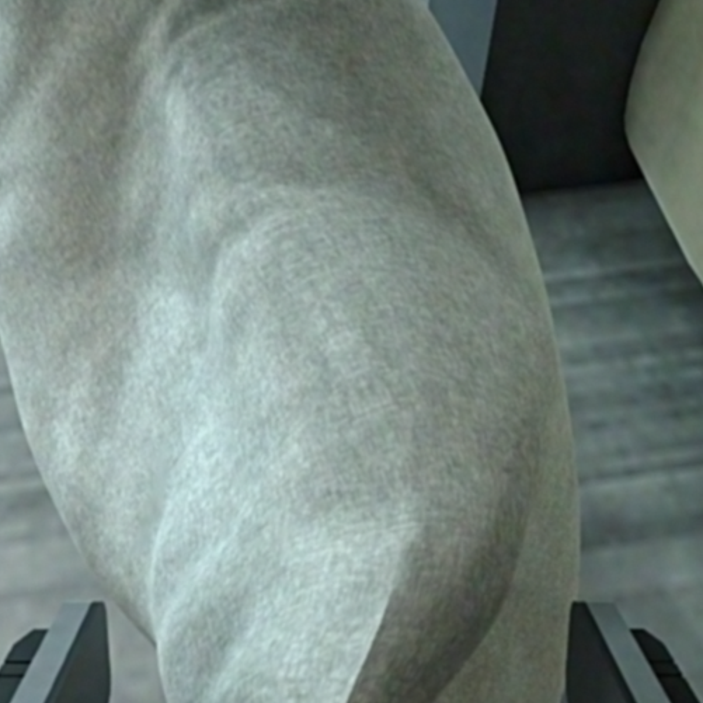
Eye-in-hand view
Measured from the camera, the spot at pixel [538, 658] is 37.8 centimetres away.
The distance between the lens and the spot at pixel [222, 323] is 22.3 centimetres.
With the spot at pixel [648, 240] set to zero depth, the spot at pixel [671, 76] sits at -11.2 centimetres.
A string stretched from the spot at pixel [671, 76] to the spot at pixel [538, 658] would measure 35.5 centimetres.
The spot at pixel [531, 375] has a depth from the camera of 21.0 centimetres.
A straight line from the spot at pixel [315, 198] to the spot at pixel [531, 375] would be 6.2 centimetres long.
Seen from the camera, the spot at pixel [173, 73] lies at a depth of 26.4 centimetres.
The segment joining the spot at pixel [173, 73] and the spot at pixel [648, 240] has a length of 49.0 centimetres.
